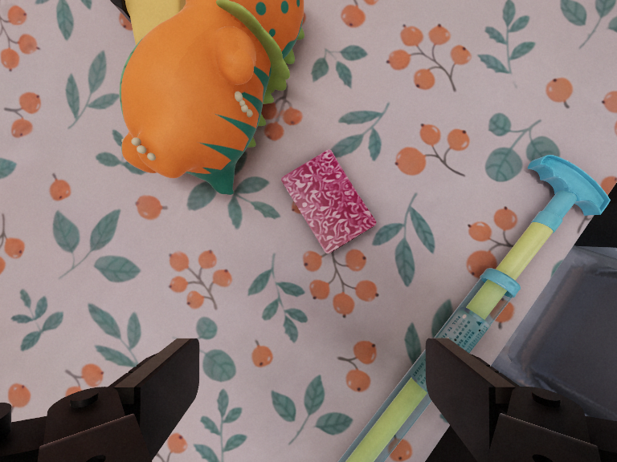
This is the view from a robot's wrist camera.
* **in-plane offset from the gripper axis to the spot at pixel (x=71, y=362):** 247 millimeters left, 82 millimeters down
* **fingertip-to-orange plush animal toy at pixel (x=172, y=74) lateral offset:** 91 millimeters left
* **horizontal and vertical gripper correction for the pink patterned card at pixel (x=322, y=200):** 12 millimeters right, 84 millimeters up
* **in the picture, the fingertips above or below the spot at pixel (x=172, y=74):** below
